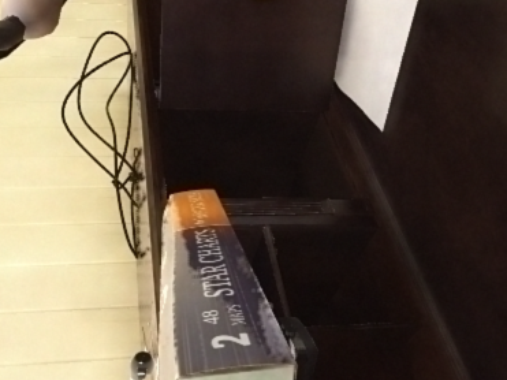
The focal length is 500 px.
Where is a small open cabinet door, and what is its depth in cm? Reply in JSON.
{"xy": [252, 21], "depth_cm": 59.5}
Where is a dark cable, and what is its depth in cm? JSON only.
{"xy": [116, 182], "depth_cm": 64.7}
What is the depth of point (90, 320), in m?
0.746
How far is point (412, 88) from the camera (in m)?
0.485
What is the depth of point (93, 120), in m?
1.027
